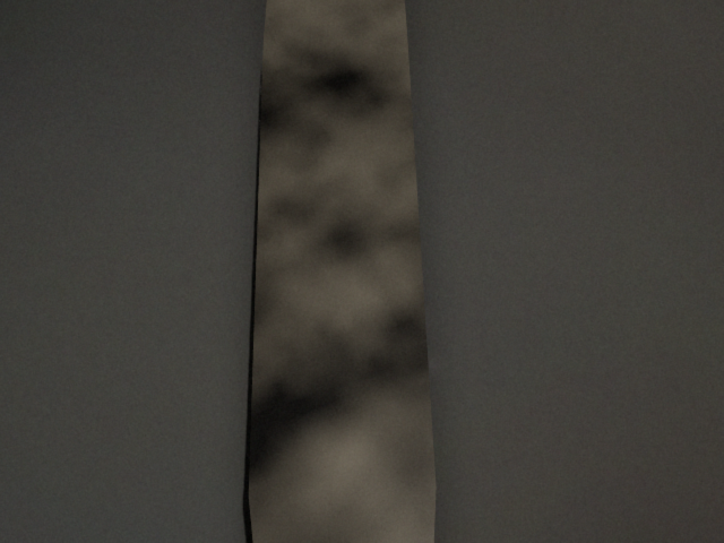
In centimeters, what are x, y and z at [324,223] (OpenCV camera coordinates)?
(-0.6, -0.8, 10.6)

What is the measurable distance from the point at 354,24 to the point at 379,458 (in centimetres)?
8.3

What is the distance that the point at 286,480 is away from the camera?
0.088 m

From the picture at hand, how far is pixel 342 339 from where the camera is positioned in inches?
3.79

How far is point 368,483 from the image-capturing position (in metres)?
0.086

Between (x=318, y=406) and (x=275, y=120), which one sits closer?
(x=318, y=406)

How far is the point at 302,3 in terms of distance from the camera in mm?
131

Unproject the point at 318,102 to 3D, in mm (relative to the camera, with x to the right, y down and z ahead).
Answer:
(-8, -31, 119)

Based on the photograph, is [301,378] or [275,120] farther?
[275,120]

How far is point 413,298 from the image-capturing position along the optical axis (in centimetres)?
9.8

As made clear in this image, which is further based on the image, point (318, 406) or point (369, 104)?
point (369, 104)

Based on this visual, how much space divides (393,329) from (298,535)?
31 mm

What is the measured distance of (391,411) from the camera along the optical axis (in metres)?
0.090

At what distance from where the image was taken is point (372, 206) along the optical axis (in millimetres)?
107

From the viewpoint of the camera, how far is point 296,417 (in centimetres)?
9.2

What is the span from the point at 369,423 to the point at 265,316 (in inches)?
0.92

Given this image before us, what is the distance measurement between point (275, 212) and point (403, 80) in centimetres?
3.5

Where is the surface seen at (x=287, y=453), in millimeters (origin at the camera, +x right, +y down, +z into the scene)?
(-10, 25, 90)

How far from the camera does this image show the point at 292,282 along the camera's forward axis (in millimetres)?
102

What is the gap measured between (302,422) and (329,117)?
0.055 metres

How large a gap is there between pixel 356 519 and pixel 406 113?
0.068 m
